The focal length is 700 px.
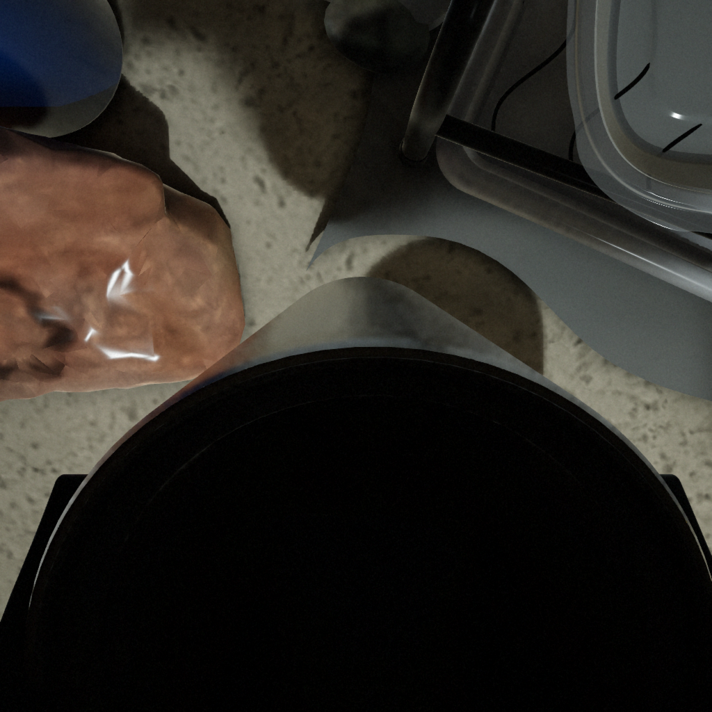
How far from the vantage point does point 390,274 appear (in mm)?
386

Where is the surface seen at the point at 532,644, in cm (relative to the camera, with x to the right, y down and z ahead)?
(2.9, 4.8, 11.6)

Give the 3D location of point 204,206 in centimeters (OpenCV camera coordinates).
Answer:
(-8.1, -7.9, 37.3)

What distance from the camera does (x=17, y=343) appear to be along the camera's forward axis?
346 mm

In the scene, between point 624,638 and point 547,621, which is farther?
point 547,621

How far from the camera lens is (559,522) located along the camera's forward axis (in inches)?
4.56

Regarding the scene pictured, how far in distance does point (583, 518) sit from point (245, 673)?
0.213ft

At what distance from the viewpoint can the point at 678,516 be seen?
0.075m

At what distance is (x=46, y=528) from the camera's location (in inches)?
3.71

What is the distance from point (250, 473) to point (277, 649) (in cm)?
5.8

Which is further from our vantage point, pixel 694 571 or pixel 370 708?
pixel 370 708

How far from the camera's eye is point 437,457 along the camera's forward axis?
0.753ft

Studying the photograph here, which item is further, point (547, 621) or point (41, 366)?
point (41, 366)

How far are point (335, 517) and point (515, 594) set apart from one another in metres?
0.083

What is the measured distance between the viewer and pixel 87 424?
404 millimetres

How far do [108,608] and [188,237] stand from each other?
0.956 ft

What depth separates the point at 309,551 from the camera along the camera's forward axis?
0.179 metres
